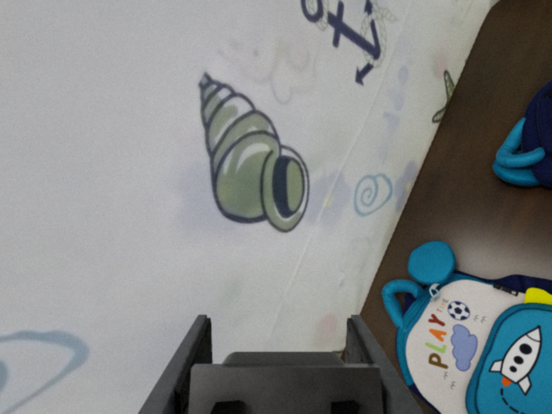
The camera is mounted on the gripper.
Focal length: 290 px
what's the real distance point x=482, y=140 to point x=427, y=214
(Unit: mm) 191 mm
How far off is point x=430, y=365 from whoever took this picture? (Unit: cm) 48.8 cm
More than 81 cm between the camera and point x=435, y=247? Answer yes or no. no
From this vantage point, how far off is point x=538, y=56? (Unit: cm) 60.1 cm
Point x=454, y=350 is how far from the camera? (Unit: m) 0.476 m
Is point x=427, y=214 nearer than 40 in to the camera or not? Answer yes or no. yes
